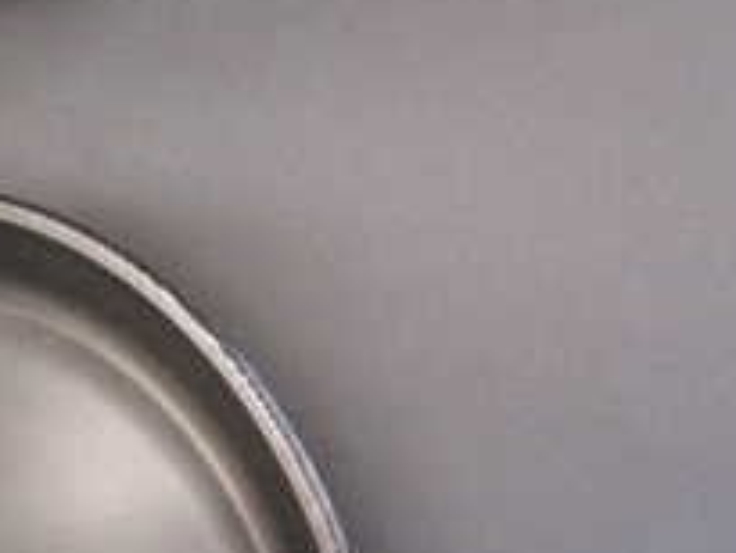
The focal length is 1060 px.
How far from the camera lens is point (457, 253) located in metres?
0.207

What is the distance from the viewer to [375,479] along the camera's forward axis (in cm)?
19.9

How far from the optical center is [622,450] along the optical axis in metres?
0.187

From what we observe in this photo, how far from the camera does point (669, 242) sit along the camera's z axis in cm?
19.5

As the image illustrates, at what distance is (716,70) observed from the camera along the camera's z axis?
0.201 m

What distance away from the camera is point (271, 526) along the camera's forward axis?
0.645ft

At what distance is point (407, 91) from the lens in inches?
8.67

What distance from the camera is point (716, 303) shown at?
0.189 metres
